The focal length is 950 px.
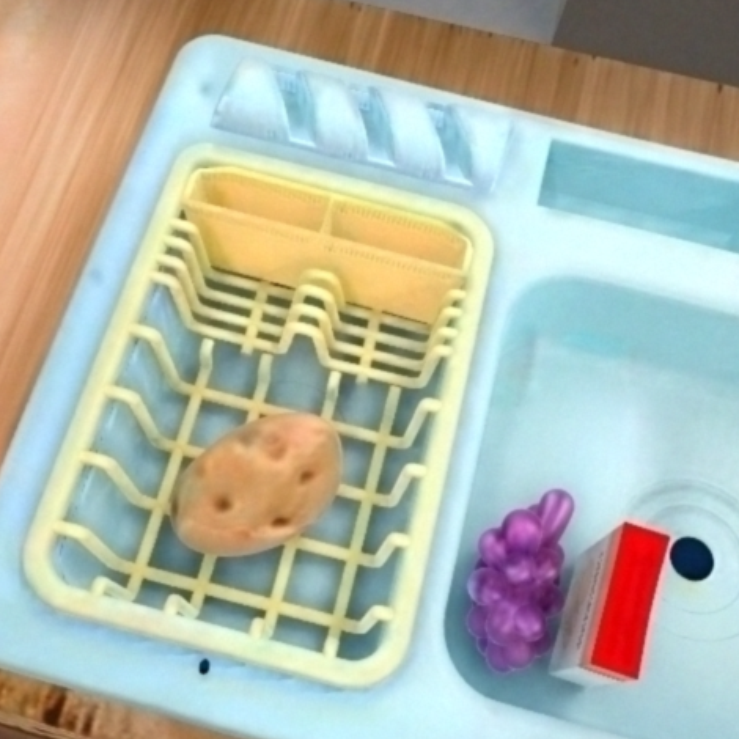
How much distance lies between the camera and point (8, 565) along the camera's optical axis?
31.3 cm

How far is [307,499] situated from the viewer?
34.2 cm

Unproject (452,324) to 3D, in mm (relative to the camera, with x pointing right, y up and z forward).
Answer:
(35, 19, 408)

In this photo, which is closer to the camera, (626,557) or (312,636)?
(626,557)

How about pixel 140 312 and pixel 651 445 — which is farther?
pixel 651 445

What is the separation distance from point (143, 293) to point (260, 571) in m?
0.116

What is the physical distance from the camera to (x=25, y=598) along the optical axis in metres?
0.309

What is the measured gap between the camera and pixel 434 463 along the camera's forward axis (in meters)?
0.328

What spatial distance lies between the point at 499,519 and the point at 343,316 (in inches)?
4.27

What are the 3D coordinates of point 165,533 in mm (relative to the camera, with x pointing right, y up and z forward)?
(-80, -65, 373)

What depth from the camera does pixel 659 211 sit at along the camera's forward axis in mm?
416

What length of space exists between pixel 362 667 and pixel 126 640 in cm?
7.7

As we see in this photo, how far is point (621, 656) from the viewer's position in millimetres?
302

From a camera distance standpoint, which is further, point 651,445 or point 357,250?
point 651,445

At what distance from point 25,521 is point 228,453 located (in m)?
0.072

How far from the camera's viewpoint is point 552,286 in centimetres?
37.2

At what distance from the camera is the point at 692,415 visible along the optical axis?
411 millimetres
